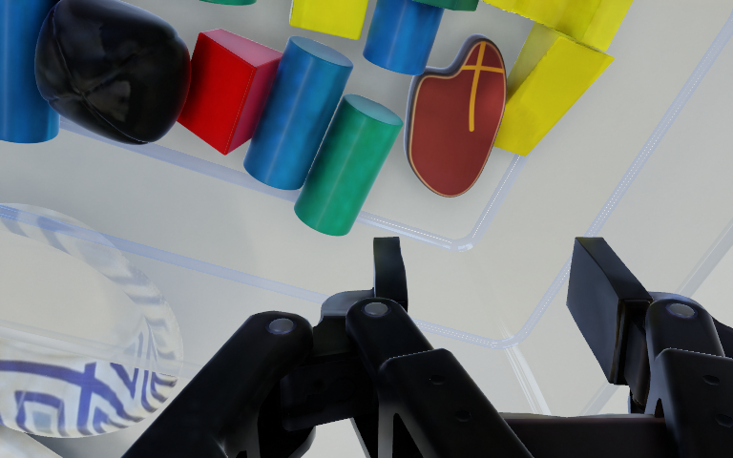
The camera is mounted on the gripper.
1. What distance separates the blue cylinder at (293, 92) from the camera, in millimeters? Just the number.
253
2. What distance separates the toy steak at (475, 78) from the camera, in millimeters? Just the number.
276
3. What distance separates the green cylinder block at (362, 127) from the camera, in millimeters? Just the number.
264
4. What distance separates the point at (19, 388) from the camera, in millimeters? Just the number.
324
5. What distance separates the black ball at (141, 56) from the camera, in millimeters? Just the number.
218
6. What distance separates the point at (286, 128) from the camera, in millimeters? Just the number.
260
